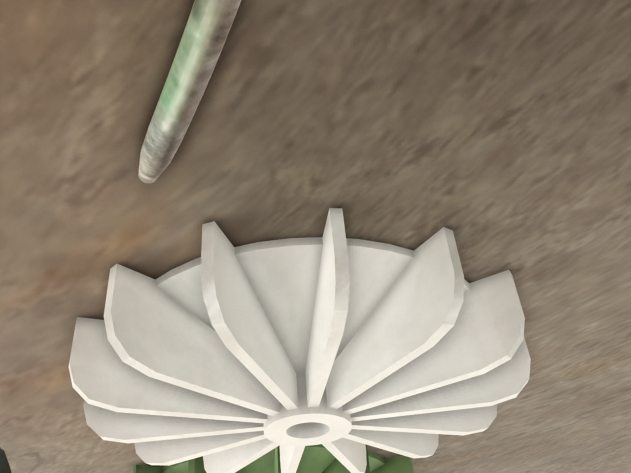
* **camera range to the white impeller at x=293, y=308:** 13.5 centimetres
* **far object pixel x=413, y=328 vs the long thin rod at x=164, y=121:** Pixel x=413, y=328
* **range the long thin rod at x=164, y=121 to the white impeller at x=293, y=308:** 5.4 centimetres
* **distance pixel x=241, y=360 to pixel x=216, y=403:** 2.6 centimetres
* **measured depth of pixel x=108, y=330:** 12.3 centimetres
